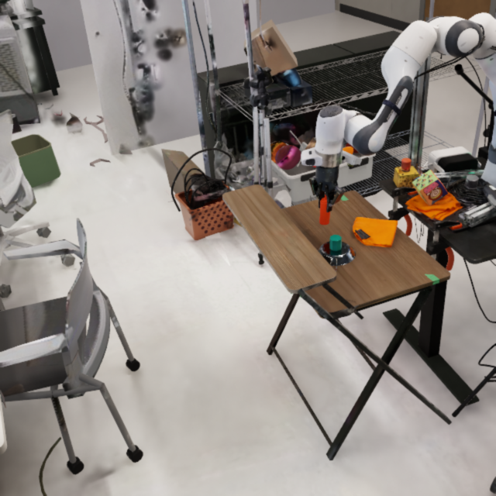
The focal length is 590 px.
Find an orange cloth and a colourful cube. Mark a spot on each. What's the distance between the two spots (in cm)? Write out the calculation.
Orange cloth: pixel (448, 200), depth ≈ 207.0 cm
Colourful cube: pixel (430, 188), depth ≈ 203.5 cm
Difference across the image ≈ 8.3 cm
Depth difference = 207.0 - 203.5 = 3.5 cm
Total distance = sqrt(difference across the image^2 + depth difference^2) = sqrt(8.3^2 + 3.5^2) = 9.0 cm
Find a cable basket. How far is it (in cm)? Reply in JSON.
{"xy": [217, 217], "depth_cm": 337.1}
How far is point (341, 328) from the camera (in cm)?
172.9
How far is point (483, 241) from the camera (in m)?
1.91
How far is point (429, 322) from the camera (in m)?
2.35
